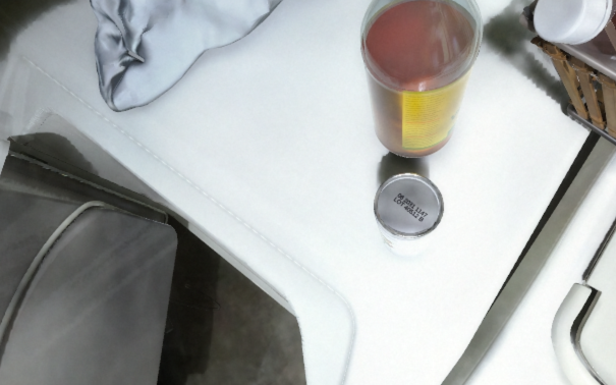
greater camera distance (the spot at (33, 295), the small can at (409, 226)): The spot at (33, 295)
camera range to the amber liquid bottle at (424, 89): 8.1 inches
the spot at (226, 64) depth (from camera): 15.5 inches
